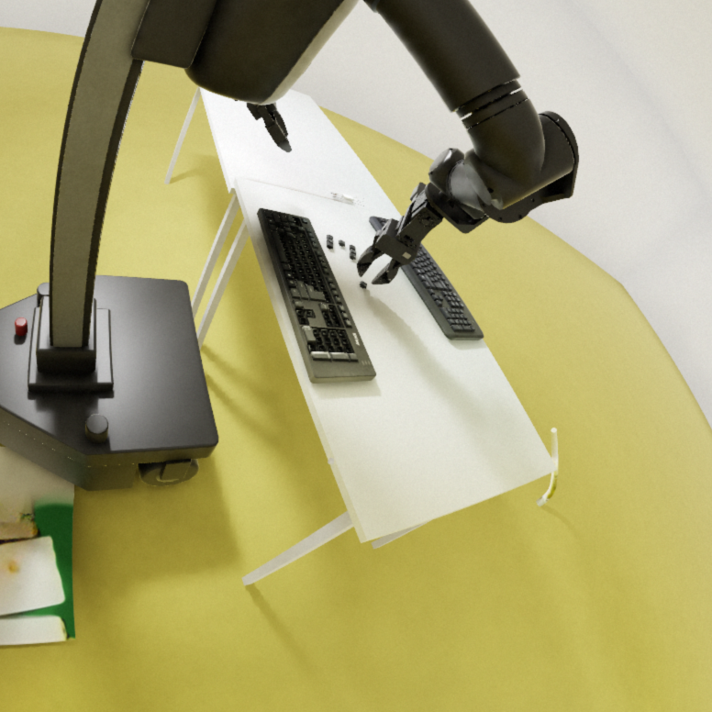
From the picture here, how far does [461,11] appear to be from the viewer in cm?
29.7

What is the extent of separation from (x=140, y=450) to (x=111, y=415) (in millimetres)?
113

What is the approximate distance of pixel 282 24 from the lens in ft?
1.374

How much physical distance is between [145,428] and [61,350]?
0.270 m

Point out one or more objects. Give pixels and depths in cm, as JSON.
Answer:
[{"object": "black keyboard", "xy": [291, 244], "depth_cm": 90.3}]

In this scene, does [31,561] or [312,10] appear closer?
[312,10]

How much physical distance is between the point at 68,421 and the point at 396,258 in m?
0.811

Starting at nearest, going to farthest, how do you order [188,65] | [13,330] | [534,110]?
1. [534,110]
2. [188,65]
3. [13,330]

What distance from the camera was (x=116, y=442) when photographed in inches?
33.51

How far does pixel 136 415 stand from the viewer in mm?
920

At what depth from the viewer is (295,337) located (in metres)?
0.745

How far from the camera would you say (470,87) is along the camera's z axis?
331mm

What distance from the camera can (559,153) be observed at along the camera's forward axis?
0.386 m

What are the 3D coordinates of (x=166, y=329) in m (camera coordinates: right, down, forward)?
(-0.532, -0.077, 1.119)

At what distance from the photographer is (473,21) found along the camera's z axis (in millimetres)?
302

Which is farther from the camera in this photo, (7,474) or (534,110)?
(7,474)

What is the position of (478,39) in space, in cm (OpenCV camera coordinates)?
(11.3, -29.1, 30.7)

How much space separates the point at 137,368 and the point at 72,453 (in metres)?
0.282
